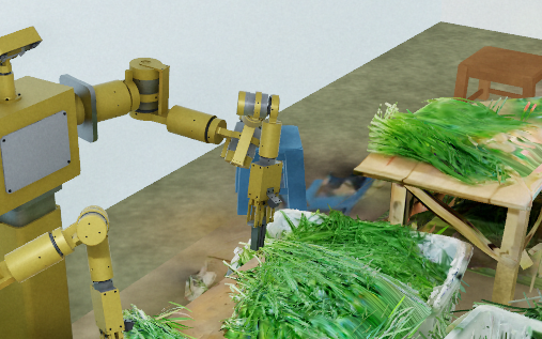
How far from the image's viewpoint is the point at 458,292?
339.8 centimetres

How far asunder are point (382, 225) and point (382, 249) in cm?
8.5

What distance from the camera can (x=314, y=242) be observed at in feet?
11.854

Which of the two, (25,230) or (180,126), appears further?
(180,126)

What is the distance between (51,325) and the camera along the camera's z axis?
292.8cm

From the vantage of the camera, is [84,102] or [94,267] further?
[84,102]

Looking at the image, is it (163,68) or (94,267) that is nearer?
(94,267)

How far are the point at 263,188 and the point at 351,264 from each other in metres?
0.361

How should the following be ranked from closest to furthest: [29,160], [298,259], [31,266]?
[31,266], [29,160], [298,259]

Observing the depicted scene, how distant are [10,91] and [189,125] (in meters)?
0.527

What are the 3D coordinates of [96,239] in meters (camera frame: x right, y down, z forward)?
(-0.357, 0.142, 2.177)

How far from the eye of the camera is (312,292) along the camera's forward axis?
2.803 metres

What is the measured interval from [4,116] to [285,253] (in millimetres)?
844

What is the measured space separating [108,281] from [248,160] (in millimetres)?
753

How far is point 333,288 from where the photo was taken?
9.167ft

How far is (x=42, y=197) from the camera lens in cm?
276.8

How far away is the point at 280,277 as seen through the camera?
2.859 metres

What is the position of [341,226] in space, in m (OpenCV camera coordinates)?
(0.238, 0.191, 3.583)

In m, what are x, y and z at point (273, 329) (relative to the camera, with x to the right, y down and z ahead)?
(0.005, 0.410, 2.718)

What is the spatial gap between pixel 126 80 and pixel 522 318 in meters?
1.319

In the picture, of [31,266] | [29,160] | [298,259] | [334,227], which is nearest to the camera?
[31,266]

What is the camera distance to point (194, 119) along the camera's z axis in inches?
116.90

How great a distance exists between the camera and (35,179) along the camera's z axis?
2727 millimetres
